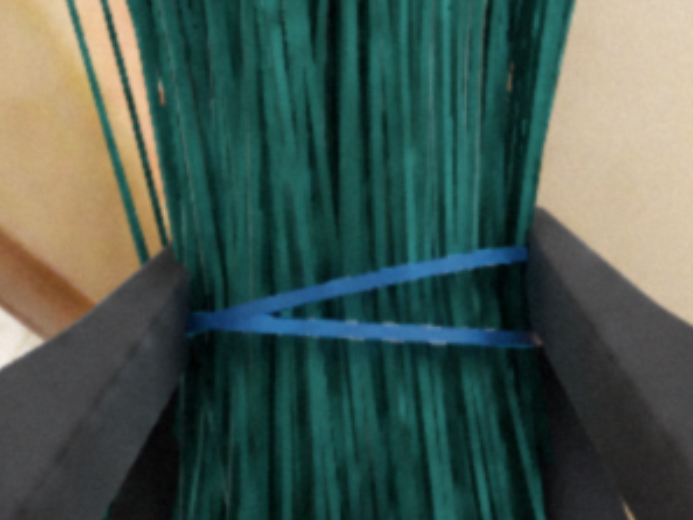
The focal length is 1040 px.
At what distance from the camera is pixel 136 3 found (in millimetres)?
108

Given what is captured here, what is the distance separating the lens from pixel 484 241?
0.342 feet

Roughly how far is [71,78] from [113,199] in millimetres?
19

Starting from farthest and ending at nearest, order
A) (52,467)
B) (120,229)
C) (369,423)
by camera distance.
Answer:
(120,229)
(369,423)
(52,467)

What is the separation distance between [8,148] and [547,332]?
9.1 cm

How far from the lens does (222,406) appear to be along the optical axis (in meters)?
0.102

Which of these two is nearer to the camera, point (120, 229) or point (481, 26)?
point (481, 26)

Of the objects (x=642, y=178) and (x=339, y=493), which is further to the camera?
(x=642, y=178)

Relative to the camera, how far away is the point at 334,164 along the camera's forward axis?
0.333 ft

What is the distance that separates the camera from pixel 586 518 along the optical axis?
105 millimetres

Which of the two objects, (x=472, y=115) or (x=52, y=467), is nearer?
(x=52, y=467)

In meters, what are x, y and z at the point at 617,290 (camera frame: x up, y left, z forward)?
(-0.003, -0.024, 0.091)

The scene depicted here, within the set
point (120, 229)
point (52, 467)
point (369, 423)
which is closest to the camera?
point (52, 467)

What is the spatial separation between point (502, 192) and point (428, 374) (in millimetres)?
23

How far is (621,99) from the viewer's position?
0.171m

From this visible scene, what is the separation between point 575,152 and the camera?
0.169 m

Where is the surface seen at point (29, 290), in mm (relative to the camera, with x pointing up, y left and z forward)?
(-5, 50, 168)

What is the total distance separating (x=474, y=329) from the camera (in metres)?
0.100

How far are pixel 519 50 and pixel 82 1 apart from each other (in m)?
0.075

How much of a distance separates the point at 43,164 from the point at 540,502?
91 mm

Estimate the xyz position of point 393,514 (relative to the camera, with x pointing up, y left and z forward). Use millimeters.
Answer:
(-23, -4, 96)

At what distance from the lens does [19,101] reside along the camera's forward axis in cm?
15.5

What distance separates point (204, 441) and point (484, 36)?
4.9 cm
